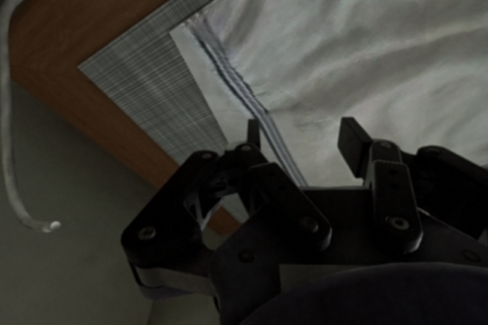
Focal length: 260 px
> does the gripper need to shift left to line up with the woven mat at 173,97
yes
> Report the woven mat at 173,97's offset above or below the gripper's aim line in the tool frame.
down by 1.8 centimetres
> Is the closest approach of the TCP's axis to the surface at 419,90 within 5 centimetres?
no
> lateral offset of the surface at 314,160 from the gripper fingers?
right by 5.0 centimetres
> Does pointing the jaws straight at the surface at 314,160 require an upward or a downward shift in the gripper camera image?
down
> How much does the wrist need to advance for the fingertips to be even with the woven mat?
around 11.9 centimetres
